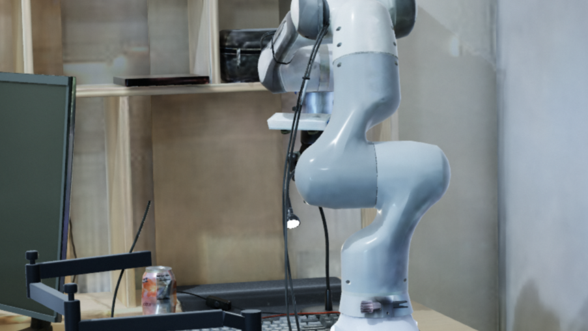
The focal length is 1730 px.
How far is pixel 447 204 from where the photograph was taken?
4144 millimetres

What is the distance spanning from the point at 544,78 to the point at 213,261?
0.86 m

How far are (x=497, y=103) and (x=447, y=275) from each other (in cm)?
43.1

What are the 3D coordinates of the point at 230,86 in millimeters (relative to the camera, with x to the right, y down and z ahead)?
(-135, -169, 3698)

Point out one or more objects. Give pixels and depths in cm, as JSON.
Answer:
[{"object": "inline cord switch", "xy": [226, 305], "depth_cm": 367.4}, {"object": "soda can", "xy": [163, 292], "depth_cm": 352.0}]

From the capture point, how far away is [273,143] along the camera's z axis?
13.063 ft

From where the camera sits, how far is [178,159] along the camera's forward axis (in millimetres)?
3929

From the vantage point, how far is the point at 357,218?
13.413ft

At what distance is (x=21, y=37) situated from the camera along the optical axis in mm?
3606

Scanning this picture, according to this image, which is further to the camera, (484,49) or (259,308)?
(484,49)

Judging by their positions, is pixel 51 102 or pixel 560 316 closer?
pixel 51 102

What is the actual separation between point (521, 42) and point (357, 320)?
137.5 cm

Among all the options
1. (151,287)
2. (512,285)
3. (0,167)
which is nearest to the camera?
(0,167)

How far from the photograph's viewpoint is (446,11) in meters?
4.11

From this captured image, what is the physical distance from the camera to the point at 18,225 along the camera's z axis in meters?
3.04

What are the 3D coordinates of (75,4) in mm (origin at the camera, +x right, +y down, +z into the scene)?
(-492, -361, 3882)

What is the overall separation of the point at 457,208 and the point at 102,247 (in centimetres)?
86.1

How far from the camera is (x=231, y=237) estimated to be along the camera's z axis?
3974 mm
